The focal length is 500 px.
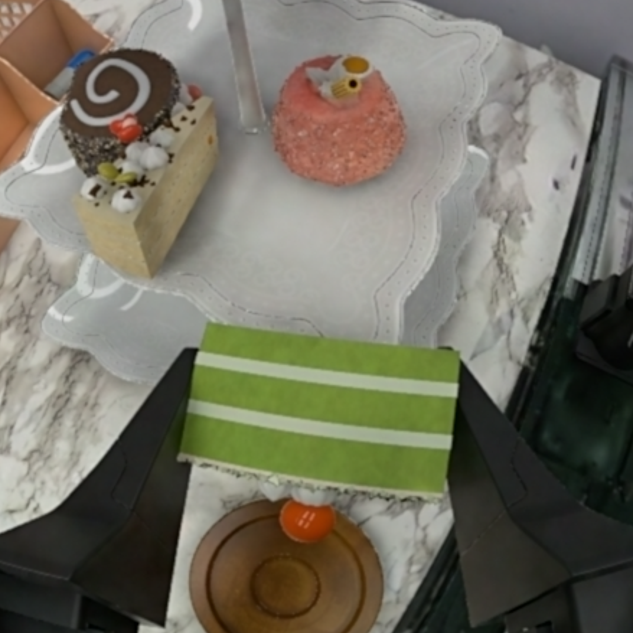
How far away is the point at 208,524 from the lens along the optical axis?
28.1cm

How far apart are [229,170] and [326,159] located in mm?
46

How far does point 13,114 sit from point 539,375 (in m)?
0.47

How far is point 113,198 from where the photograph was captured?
0.487ft

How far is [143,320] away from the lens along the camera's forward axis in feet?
1.04

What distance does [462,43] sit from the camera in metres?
0.21

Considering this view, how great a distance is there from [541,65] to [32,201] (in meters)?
0.45

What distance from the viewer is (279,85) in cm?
22.4

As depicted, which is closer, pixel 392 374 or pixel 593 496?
pixel 392 374

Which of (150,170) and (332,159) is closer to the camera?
(150,170)

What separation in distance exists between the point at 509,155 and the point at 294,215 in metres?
0.26

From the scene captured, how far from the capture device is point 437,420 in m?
0.11

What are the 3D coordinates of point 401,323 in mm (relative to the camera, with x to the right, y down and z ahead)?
(28, 3, 161)

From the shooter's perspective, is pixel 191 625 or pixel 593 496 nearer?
pixel 191 625

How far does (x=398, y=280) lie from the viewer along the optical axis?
0.561ft

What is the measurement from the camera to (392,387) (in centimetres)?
11.4

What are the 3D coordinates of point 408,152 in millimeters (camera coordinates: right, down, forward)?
(40, -69, 200)
